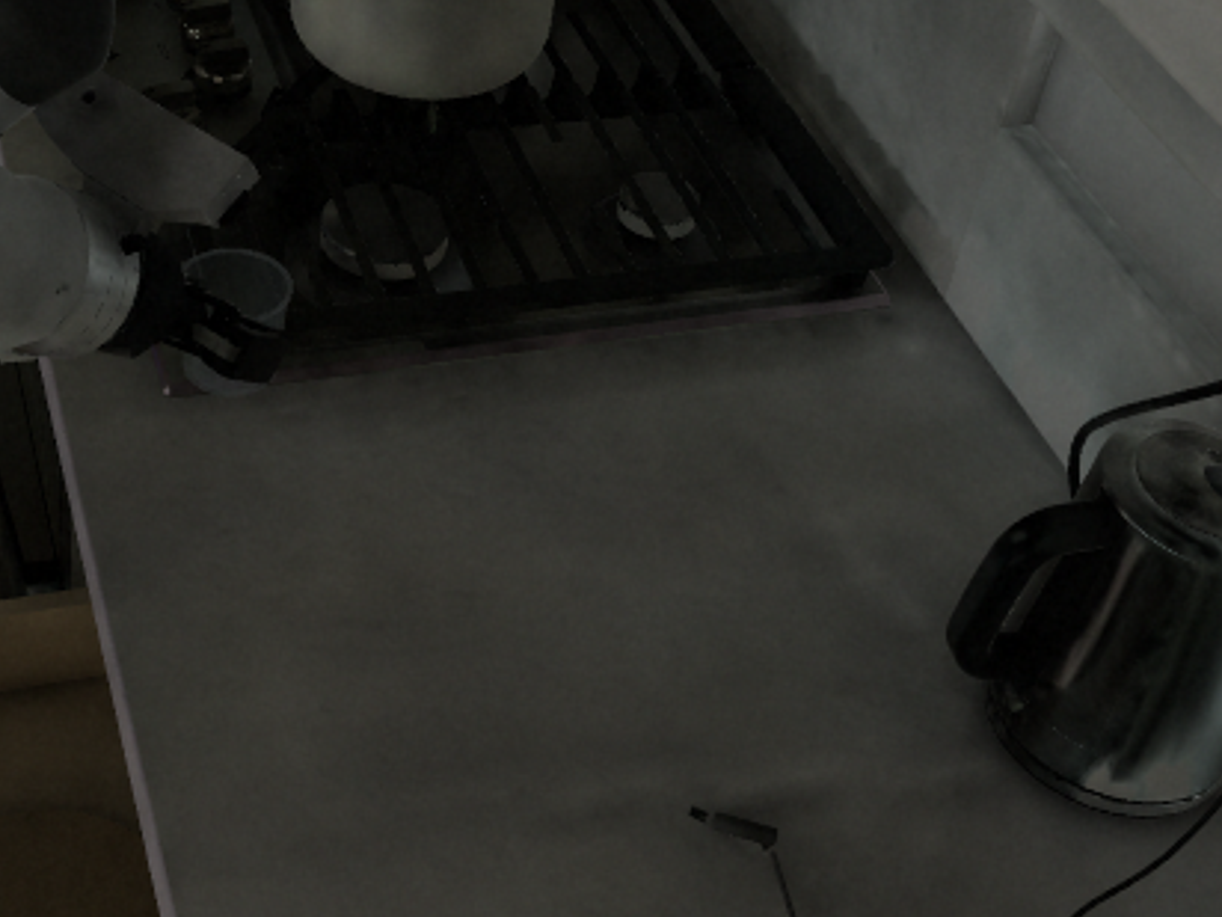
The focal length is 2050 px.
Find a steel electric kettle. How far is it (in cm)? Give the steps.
Pixel: (1128, 663)
Opposite edges: (1059, 777), (1189, 421)
Apparent size = sqrt((1189 - 1059)**2 + (777 - 421)**2) = 379 px
True size ~ 20.8 cm
Depth = focal length * true size / apparent size = 2050 * 20.8 / 379 = 112.5 cm
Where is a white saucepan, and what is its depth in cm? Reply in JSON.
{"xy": [375, 48], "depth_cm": 146.5}
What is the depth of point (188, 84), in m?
1.48
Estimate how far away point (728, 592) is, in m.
1.23
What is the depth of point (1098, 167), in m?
1.33
